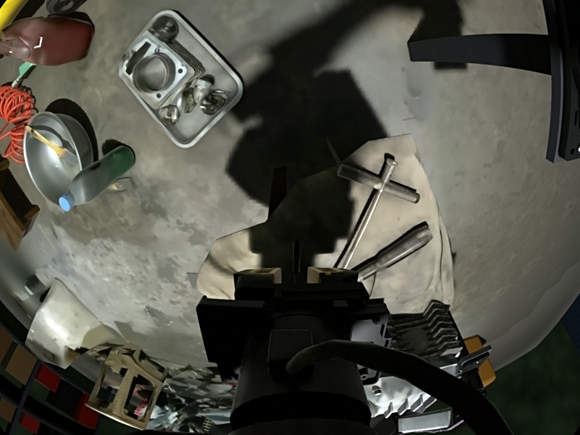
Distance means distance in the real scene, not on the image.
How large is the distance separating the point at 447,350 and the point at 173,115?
620 millimetres

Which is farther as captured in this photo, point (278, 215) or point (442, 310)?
point (442, 310)

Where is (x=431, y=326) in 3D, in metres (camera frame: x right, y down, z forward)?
(0.204, 0.158, 0.290)

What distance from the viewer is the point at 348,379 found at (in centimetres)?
7.6

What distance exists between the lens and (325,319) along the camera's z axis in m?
0.110

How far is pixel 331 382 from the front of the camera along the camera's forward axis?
7.1 cm

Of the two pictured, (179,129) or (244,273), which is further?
(179,129)

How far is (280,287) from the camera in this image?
4.93 inches

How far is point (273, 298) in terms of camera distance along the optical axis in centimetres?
12.6

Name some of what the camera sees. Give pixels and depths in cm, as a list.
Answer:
- bottle [92, 182]: 36.1 cm
- maroon plastic jug [66, 50]: 27.3 cm
- grey cylinder block [167, 79]: 35.1 cm
- yellow paint brush [62, 153]: 44.6 cm

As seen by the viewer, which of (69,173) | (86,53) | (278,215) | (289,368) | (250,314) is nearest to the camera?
(289,368)

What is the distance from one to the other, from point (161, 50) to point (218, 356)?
18.08 inches

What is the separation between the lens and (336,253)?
238 mm

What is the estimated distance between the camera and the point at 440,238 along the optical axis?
0.749 feet

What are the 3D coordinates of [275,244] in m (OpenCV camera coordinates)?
(-0.013, 0.025, 0.230)

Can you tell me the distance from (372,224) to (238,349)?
0.160 m

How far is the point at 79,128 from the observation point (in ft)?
1.345

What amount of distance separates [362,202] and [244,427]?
187 millimetres
